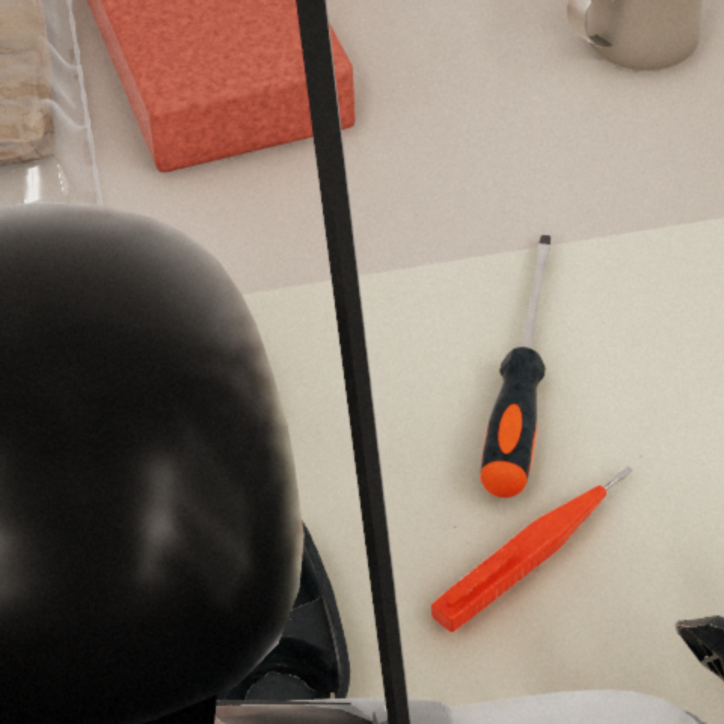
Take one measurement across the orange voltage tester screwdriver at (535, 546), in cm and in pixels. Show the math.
True size: about 1.8 cm
Edge pixels: (522, 530), (545, 559)
Size in the image = sqrt((545 - 522)^2 + (559 - 530)^2) = 37 px
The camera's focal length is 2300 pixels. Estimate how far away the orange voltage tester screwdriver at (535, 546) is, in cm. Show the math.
Distance from the camera = focal length * true size / size in the image = 2300 * 1.8 / 37 = 111.9 cm
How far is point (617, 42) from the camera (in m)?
1.298
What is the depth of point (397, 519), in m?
1.082
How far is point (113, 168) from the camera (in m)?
1.252
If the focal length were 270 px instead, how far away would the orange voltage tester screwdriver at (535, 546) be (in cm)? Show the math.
Distance from the camera = focal length * true size / size in the image = 270 * 1.8 / 37 = 13.1 cm
